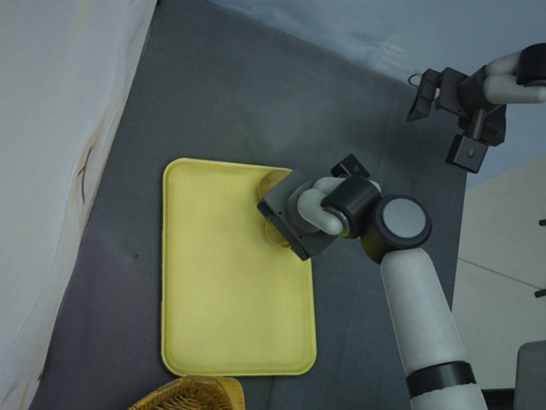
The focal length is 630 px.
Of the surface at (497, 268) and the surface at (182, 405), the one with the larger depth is the surface at (497, 268).
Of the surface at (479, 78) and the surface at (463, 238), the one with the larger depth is the surface at (463, 238).
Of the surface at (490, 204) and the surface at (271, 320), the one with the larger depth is the surface at (490, 204).
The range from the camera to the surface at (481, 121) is 82 cm.
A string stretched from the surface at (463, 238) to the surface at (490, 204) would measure 17 cm.
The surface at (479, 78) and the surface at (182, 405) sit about 57 cm from each other.
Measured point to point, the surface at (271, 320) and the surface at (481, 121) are 39 cm apart.
